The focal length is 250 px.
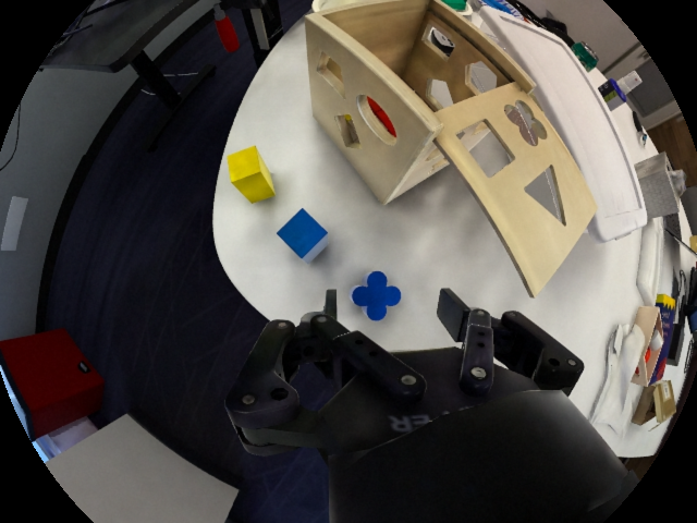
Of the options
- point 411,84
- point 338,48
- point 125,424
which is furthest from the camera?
point 125,424

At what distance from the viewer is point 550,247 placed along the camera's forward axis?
132 mm

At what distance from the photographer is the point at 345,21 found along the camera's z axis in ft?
0.452

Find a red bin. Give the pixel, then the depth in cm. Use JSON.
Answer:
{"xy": [85, 372], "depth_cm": 76.8}

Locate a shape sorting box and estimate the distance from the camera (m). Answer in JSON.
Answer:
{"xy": [369, 55], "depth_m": 0.121}

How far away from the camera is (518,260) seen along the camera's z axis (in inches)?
5.08

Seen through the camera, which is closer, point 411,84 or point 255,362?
point 255,362

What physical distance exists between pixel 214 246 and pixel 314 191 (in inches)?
35.35

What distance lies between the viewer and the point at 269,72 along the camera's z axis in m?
0.267

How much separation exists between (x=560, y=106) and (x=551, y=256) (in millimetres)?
181

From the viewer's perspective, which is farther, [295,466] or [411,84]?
[295,466]

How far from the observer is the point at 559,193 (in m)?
0.138

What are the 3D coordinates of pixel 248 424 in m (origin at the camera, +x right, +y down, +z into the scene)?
(-0.030, 0.049, 0.061)

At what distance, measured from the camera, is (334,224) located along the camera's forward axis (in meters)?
0.256

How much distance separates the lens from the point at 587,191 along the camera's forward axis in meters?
0.141

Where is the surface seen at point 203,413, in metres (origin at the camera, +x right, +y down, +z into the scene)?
(-0.690, 0.722, 0.903)

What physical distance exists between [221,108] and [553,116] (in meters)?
1.387

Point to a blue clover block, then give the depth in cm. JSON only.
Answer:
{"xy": [376, 303], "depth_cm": 21.2}

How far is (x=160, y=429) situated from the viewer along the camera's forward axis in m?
0.846

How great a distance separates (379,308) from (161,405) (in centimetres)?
137.8
